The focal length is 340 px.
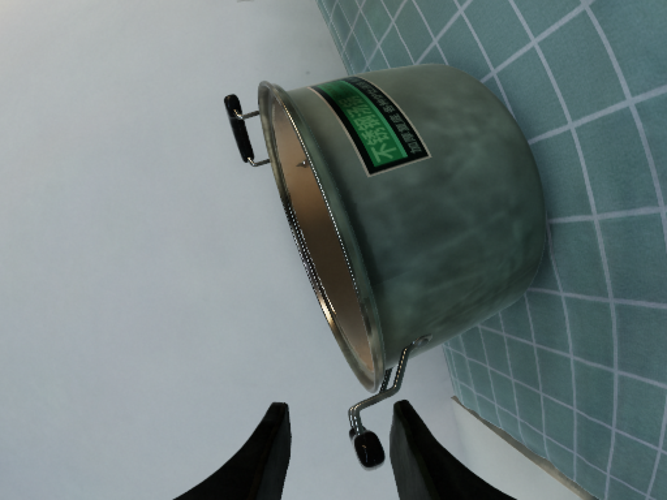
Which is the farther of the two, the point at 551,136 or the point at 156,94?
the point at 156,94

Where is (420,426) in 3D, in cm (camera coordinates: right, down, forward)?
(2.8, 5.8, 9.8)

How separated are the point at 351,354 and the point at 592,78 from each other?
10.24 inches

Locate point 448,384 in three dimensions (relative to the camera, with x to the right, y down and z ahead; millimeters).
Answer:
(161, 188, 425)

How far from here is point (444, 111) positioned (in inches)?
6.12

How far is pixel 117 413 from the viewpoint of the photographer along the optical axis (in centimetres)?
34.2

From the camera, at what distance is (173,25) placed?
342 mm

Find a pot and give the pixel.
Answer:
(364, 184)

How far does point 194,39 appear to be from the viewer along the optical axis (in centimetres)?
34.9

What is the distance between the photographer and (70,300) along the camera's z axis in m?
0.329

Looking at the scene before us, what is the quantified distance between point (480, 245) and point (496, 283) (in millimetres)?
32

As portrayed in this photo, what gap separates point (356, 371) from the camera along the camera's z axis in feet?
0.830

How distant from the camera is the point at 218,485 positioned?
0.069m

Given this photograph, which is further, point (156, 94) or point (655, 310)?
point (156, 94)

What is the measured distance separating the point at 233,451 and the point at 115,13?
625 mm

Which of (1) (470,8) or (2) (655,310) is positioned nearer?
(2) (655,310)

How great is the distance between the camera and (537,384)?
22.4 centimetres

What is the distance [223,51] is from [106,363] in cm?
41.9
